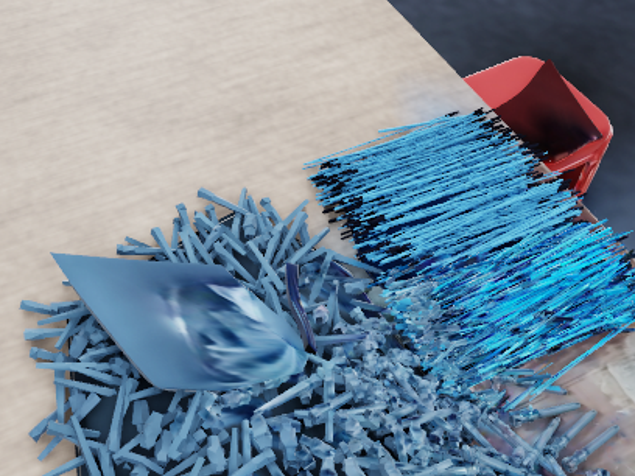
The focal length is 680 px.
> the depth at the spot at pixel (360, 125) in cm? Leave out the unit.
120.0
> the depth at the spot at pixel (33, 417) in cm? Leave out the unit.
82.1
> the depth at the spot at pixel (624, 101) in cm? Leave out the unit.
252.3
> the depth at the spot at pixel (151, 39) in cm? Leave out the unit.
125.5
